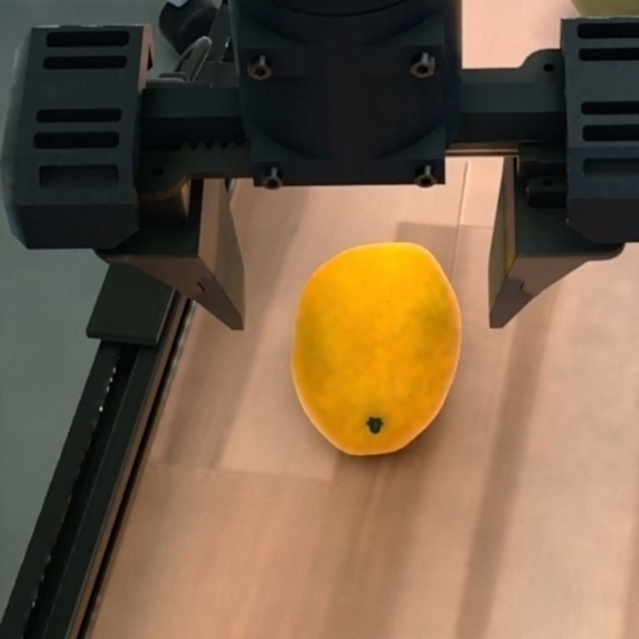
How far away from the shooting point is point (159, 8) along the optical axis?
2.22m

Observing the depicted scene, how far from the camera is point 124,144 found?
59.4 centimetres

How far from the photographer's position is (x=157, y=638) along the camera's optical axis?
652mm

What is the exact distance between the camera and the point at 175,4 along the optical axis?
6.982 ft

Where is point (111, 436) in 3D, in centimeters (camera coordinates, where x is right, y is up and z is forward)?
(-6.0, -3.4, 67.9)

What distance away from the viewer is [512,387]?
0.71 meters

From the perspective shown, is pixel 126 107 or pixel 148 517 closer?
pixel 126 107

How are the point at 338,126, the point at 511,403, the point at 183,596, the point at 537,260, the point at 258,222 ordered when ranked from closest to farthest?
the point at 338,126 < the point at 537,260 < the point at 183,596 < the point at 511,403 < the point at 258,222

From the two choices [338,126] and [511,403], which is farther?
[511,403]

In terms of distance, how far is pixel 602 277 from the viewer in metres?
0.74

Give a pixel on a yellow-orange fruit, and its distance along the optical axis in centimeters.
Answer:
(367, 312), 66.6 centimeters

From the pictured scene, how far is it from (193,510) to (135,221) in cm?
11.6

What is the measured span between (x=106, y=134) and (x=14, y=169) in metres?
0.03

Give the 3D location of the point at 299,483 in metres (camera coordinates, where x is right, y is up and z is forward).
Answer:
(-0.006, -0.048, 0.689)

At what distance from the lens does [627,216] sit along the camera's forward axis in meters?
0.59

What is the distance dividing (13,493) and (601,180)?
126.1 cm

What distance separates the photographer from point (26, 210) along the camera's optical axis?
1.962 ft

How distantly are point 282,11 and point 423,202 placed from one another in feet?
0.77
